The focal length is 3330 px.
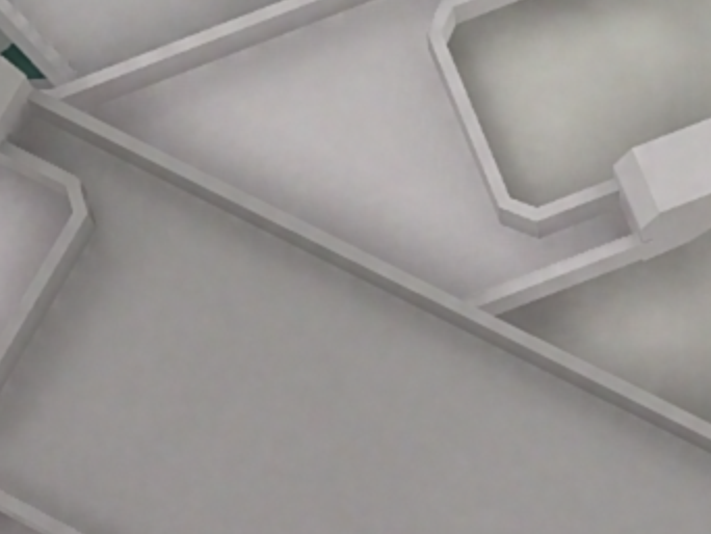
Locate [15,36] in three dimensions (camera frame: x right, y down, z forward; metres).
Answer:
(-0.035, -0.024, 0.343)

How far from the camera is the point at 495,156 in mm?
338

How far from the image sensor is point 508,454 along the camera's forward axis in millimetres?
313

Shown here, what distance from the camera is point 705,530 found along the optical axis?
309 millimetres

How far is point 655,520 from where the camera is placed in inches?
12.19

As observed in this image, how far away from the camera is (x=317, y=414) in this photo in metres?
0.32

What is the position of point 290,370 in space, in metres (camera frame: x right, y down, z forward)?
(-0.006, 0.010, 0.317)

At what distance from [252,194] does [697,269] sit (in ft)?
0.15

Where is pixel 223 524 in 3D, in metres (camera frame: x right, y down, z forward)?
(-0.012, 0.024, 0.313)

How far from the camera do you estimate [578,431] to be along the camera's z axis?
313 millimetres

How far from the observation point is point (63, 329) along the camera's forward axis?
0.32 metres

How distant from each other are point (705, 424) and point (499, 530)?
22mm

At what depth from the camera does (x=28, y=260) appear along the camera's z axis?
0.33 metres

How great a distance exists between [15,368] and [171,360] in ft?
0.05

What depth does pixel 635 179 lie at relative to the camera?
1.039 ft
